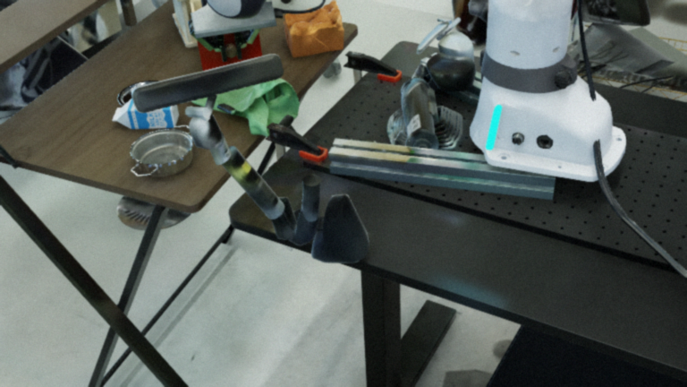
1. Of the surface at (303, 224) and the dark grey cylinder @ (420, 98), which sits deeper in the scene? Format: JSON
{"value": "dark grey cylinder @ (420, 98)"}
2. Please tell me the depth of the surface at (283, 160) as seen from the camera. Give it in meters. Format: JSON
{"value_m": 1.30}
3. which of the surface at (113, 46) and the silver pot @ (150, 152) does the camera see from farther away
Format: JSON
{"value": "surface at (113, 46)"}
